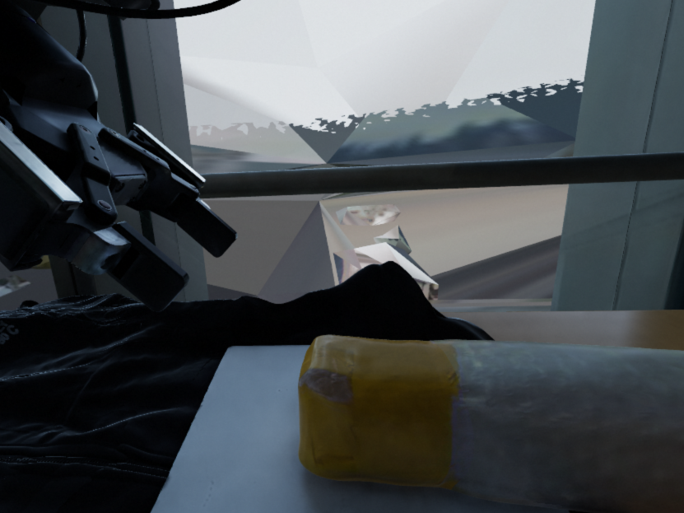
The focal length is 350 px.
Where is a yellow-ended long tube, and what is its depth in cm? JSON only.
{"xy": [545, 441], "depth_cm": 15.3}
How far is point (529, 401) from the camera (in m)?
0.16
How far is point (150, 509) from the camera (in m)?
0.18
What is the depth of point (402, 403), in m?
0.17
